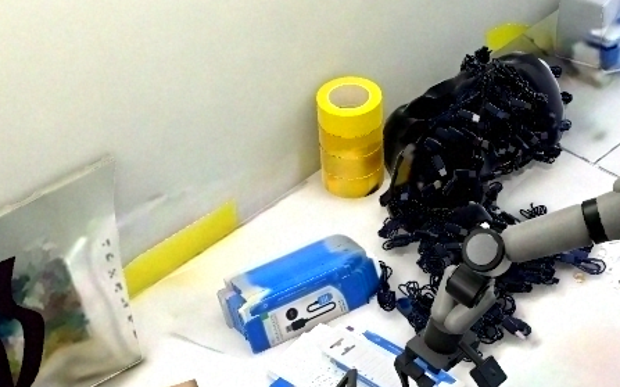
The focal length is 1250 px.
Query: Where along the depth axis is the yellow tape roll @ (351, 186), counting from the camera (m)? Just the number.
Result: 2.32
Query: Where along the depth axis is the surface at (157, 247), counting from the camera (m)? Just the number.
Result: 2.18
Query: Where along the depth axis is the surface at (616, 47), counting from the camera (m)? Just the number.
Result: 2.54
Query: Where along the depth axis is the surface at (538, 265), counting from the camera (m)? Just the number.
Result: 2.10
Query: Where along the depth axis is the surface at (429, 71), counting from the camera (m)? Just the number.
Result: 2.53
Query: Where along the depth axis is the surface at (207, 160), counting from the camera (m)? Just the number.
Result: 2.17
